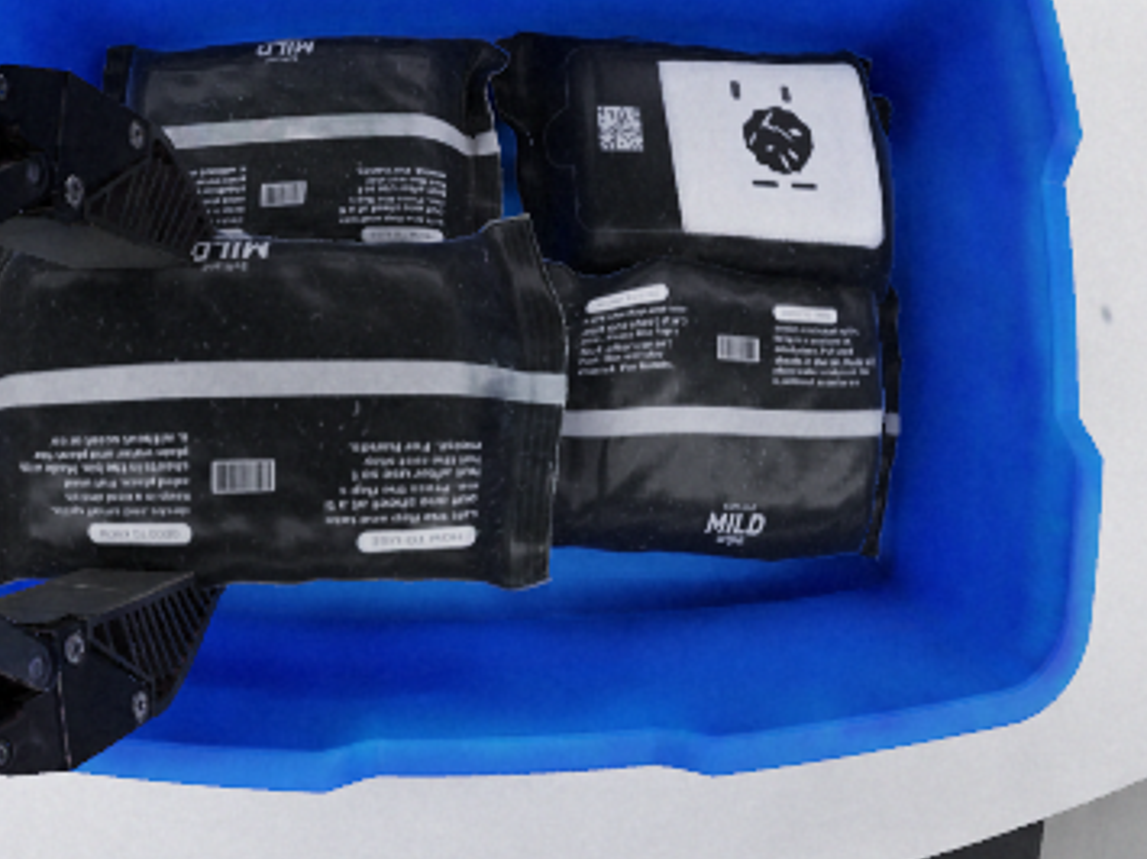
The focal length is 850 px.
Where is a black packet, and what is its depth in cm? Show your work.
Position in the image: (434, 385)
Edges: (255, 583), (258, 235)
Apparent size = sqrt((258 - 255)^2 + (583 - 235)^2) = 348 px
Physical size: about 7.1 cm
Distance from the camera = focal length * physical size / apparent size = 850 * 7.1 / 348 = 17.3 cm
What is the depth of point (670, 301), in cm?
22.4
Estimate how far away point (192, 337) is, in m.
0.16
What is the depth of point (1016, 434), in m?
0.21
